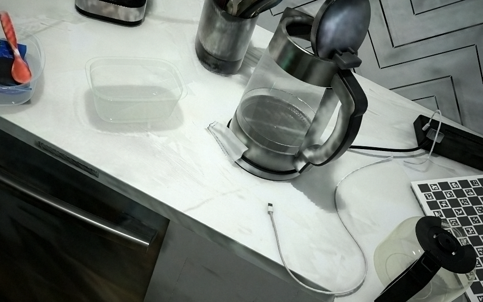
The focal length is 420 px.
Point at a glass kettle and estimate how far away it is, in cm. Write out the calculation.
Pixel: (281, 86)
Edges: (259, 59), (367, 106)
Apparent span = √((367 - 259)² + (106 - 59)²) = 118 px
Actual span ≈ 17.3 cm
Distance from the camera = focal length × actual span / apparent span = 420 × 17.3 / 118 = 61.6 cm
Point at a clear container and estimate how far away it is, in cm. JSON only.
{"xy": [134, 91], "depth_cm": 75.7}
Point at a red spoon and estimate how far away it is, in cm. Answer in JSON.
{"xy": [25, 75], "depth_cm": 65.3}
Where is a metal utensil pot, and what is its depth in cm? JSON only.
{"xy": [213, 47], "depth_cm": 84.0}
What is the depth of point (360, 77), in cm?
106.3
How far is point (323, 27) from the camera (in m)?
0.542
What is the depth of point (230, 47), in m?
0.833
